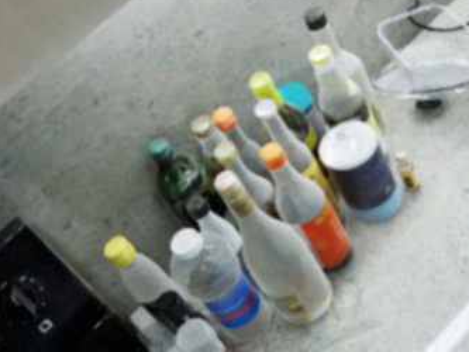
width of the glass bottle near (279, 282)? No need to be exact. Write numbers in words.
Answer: Eight centimetres
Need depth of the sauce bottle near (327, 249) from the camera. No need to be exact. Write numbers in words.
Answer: One hundred twelve centimetres
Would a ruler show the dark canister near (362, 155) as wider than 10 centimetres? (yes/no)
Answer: No
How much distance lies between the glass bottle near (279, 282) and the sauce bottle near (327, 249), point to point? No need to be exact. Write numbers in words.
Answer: Ten centimetres
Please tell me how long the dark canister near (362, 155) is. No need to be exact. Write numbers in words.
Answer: Sixteen centimetres
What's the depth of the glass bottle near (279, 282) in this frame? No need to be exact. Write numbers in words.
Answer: One hundred five centimetres
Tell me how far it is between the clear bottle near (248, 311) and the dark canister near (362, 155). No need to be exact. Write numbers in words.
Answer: Twenty-seven centimetres
